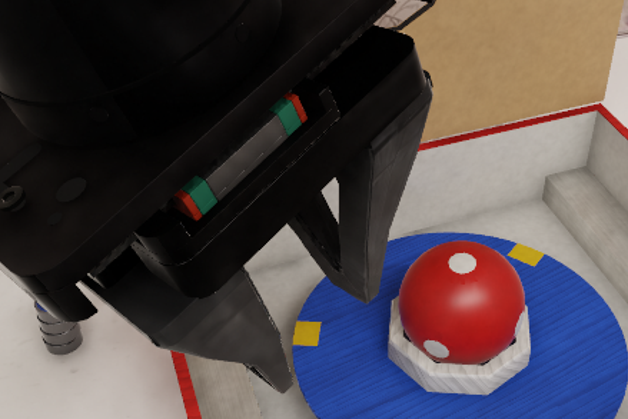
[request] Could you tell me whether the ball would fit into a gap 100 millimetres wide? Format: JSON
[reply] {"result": true}
